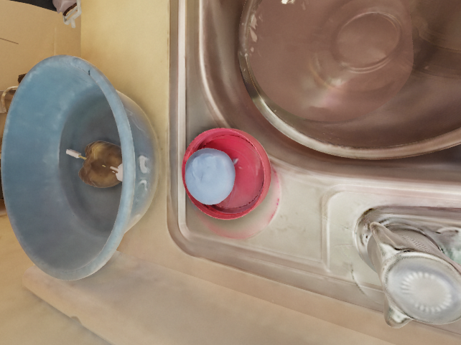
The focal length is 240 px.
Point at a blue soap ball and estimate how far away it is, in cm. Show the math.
Position in the image: (205, 186)
Edge pixels: (210, 148), (210, 204)
Apparent span = 204 - 148 = 56 px
Physical span: about 5.4 cm
Distance = focal length * physical span / apparent span = 240 * 5.4 / 56 = 23.1 cm
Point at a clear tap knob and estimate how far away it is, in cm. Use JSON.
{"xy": [413, 259], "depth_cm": 12.3}
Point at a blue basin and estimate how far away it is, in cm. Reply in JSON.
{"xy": [60, 118], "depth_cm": 34.3}
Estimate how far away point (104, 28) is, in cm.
33.8
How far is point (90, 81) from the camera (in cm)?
29.0
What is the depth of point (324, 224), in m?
0.20
